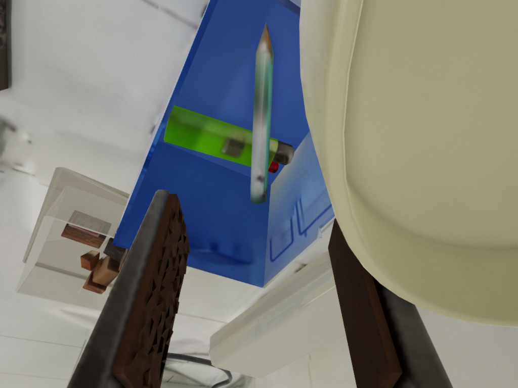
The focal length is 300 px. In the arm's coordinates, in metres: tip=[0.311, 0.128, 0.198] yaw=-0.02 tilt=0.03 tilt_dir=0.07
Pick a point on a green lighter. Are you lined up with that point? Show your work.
Green lighter: at (218, 137)
Where the gripper would land: (252, 81)
Offset right in the picture: about -0.022 m
Offset up in the picture: about -0.030 m
Picture right, in the arm's axes = (cos(yaw), sin(yaw)) = (cos(-0.02), sin(-0.02)) = (1.000, -0.020)
Picture up, in the arm's axes = (-sin(yaw), cos(yaw)) = (0.020, 1.000)
Move = offset right * picture right + offset up * picture up = -0.022 * (1.000, -0.020) + (-0.030) * (0.020, 1.000) = (-0.023, -0.030) m
New position = tip + move = (0.311, 0.128) + (-0.023, -0.030) = (0.288, 0.098) m
Distance to move = sqrt((-0.023)^2 + (-0.030)^2) = 0.038 m
Lined up (within 0.02 m)? 0.038 >= 0.02, so no
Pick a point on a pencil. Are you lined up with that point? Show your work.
Pencil: at (258, 193)
Where the gripper would land: (252, 81)
Offset right in the picture: about 0.002 m
Offset up in the picture: about -0.062 m
Picture right, in the arm's axes = (cos(yaw), sin(yaw)) = (cos(-0.02), sin(-0.02)) = (1.000, -0.020)
Picture up, in the arm's axes = (-sin(yaw), cos(yaw)) = (0.020, 1.000)
Move = offset right * picture right + offset up * picture up = 0.002 * (1.000, -0.020) + (-0.062) * (0.020, 1.000) = (0.001, -0.062) m
New position = tip + move = (0.311, 0.128) + (0.001, -0.062) = (0.312, 0.066) m
Distance to move = sqrt(0.001^2 + (-0.062)^2) = 0.062 m
Lined up (within 0.02 m)? 0.062 >= 0.02, so no
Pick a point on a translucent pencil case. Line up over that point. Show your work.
Translucent pencil case: at (252, 349)
Where the gripper would land: (252, 81)
Offset right in the picture: about -0.004 m
Offset up in the picture: about -0.308 m
Picture right, in the arm's axes = (cos(yaw), sin(yaw)) = (cos(-0.02), sin(-0.02)) = (1.000, -0.020)
Picture up, in the arm's axes = (-sin(yaw), cos(yaw)) = (0.020, 1.000)
Move = offset right * picture right + offset up * picture up = -0.004 * (1.000, -0.020) + (-0.308) * (0.020, 1.000) = (-0.010, -0.308) m
New position = tip + move = (0.311, 0.128) + (-0.010, -0.308) = (0.301, -0.180) m
Distance to move = sqrt((-0.010)^2 + (-0.308)^2) = 0.308 m
Lined up to begin with (within 0.02 m)? 0.308 >= 0.02, so no
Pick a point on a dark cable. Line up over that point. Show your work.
Dark cable: at (178, 355)
Where the gripper would land: (252, 81)
Offset right in the picture: about -0.108 m
Offset up in the picture: about -0.383 m
Picture right, in the arm's axes = (cos(yaw), sin(yaw)) = (cos(-0.02), sin(-0.02)) = (1.000, -0.020)
Picture up, in the arm's axes = (-sin(yaw), cos(yaw)) = (0.020, 1.000)
Move = offset right * picture right + offset up * picture up = -0.108 * (1.000, -0.020) + (-0.383) * (0.020, 1.000) = (-0.116, -0.381) m
New position = tip + move = (0.311, 0.128) + (-0.116, -0.381) = (0.195, -0.253) m
Distance to move = sqrt((-0.116)^2 + (-0.381)^2) = 0.398 m
Lined up to begin with (within 0.02 m)? 0.398 >= 0.02, so no
